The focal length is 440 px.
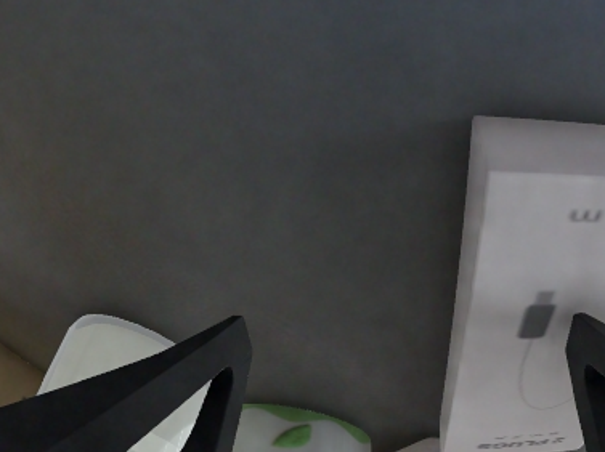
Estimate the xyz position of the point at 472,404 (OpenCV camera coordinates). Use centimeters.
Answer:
(5.8, 6.7, 14.3)

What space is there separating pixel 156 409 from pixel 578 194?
93 millimetres

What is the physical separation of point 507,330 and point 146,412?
91 millimetres

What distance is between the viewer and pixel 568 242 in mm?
83

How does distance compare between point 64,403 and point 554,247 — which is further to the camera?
point 554,247

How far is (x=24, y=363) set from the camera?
0.908ft

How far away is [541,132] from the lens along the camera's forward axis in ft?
0.27

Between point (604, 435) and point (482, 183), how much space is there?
68 mm

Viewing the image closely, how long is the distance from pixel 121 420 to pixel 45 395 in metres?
0.01

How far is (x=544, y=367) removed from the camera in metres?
0.12

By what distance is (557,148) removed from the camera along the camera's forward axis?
79mm

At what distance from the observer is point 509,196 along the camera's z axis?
0.08 metres

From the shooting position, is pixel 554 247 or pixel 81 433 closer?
pixel 81 433

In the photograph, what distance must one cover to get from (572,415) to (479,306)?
98mm

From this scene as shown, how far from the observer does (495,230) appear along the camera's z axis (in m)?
0.09

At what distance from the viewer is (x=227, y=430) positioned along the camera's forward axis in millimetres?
105

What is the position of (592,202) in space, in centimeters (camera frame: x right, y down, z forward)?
(5.8, -0.4, 7.5)

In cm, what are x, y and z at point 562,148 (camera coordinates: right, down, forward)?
(5.3, -1.6, 7.8)

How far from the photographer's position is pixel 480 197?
0.08 meters
